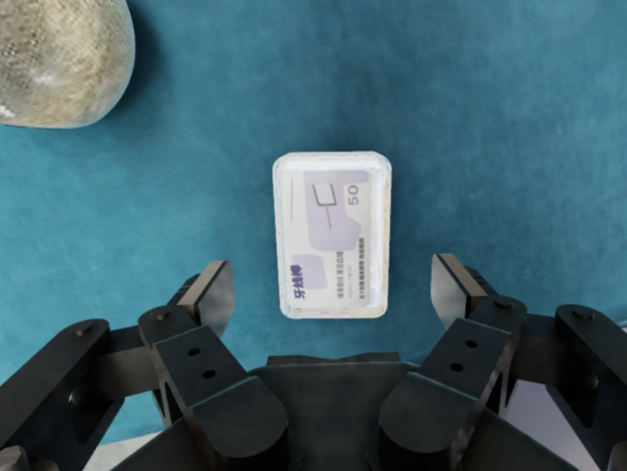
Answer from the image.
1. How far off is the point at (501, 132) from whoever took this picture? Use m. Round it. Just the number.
0.20
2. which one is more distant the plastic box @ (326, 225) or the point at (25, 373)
plastic box @ (326, 225)
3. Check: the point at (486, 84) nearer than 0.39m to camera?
Yes.
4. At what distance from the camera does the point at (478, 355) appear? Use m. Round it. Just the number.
0.08
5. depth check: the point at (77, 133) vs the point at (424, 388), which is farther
point at (77, 133)
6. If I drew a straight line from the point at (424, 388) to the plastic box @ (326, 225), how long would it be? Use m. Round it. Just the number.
0.13
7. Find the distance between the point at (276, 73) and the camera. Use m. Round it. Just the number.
0.19
